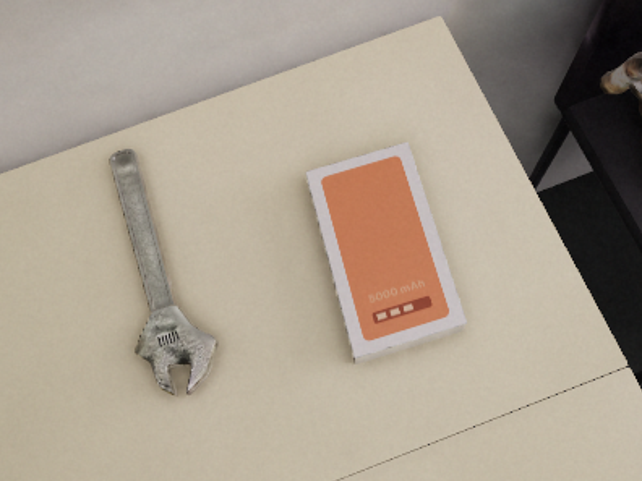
In camera coordinates, the orange white phone box at [409, 284] has a depth of 22.6 inches.
The estimated depth of the surface at [350, 384] from the camera is 22.7 inches.
The range from the camera to the silver adjustable wrench at [166, 352] is 22.9 inches.
